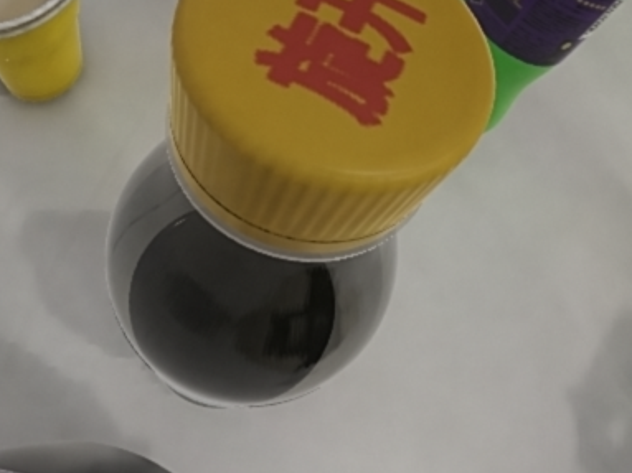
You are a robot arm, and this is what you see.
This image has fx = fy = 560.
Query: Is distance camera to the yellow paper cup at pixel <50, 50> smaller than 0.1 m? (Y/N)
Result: N
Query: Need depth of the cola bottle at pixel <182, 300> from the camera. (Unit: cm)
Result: 8.3 cm.
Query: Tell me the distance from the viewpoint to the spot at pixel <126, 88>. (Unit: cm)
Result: It's 30.7 cm away.
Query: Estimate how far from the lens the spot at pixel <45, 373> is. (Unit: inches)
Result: Roughly 9.9 in from the viewpoint.
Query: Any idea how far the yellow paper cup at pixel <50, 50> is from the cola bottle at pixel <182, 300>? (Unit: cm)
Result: I'd say 22.9 cm.
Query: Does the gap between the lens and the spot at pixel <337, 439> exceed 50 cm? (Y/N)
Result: N
